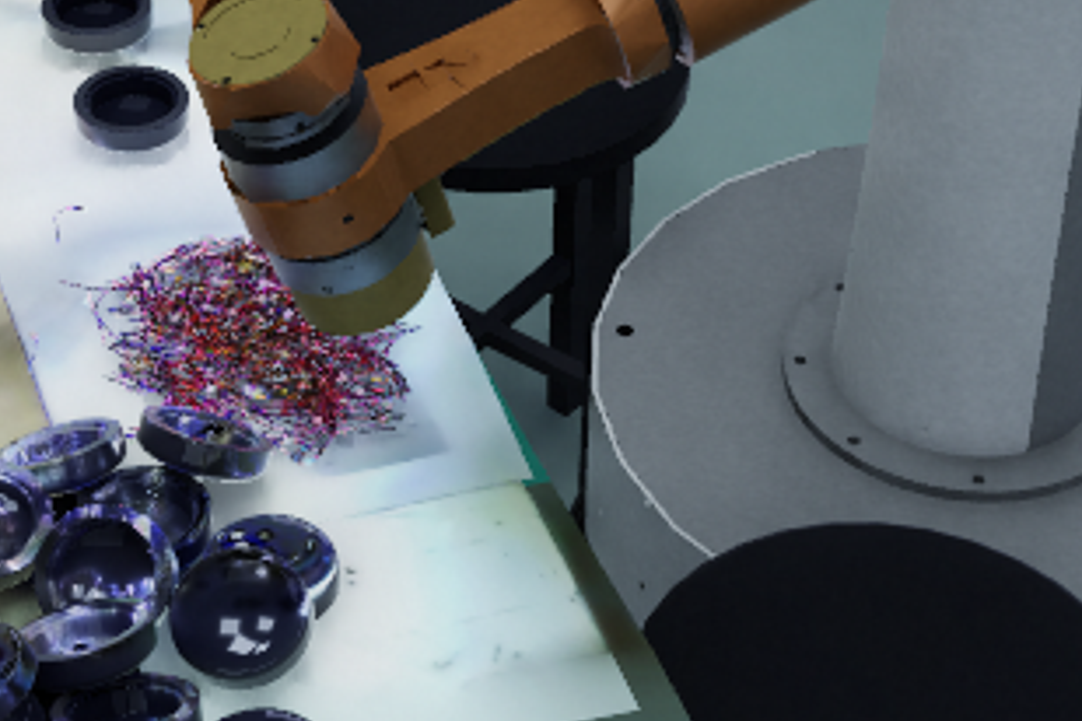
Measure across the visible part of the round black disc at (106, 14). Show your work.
Actual span ≈ 6.3 cm
Edge pixels: (42, 14), (154, 14)
Span in pixels = 154 − 42 = 112 px
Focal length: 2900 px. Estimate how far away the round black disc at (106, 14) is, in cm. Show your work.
Distance = focal length × actual span / span in pixels = 2900 × 6.3 / 112 = 163.1 cm
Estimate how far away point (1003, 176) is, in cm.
181.5
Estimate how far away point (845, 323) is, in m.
1.99
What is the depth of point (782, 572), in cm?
172.1
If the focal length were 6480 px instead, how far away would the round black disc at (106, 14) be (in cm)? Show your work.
Distance = focal length × actual span / span in pixels = 6480 × 6.3 / 112 = 364.5 cm
